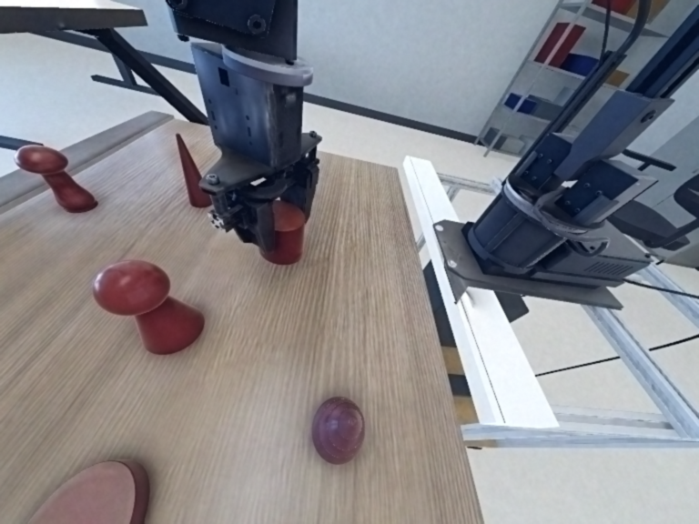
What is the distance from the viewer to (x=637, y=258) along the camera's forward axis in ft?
0.830

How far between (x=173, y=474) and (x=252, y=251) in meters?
0.165

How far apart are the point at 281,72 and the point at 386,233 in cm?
21.5

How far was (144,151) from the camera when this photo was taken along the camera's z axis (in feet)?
0.975

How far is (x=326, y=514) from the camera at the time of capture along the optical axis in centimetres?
11.9

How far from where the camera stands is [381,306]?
0.213 m

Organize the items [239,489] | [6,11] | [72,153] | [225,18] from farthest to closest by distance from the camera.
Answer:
[72,153]
[6,11]
[239,489]
[225,18]

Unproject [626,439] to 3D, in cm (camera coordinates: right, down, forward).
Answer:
(50.7, 32.5, 39.5)

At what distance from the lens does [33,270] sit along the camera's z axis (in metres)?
0.169

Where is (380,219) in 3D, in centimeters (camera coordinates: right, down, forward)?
(4.4, -6.0, 30.5)

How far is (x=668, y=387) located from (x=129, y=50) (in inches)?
31.58

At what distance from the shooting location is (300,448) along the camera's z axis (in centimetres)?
13.4

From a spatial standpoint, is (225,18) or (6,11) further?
(6,11)

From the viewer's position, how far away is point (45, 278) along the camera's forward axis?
0.167 meters

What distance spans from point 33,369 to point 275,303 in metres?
0.145

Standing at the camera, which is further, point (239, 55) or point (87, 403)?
point (87, 403)

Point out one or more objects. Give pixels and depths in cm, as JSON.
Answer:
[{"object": "maroon cone", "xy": [206, 200], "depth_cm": 24.7}]

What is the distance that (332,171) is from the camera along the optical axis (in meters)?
0.366
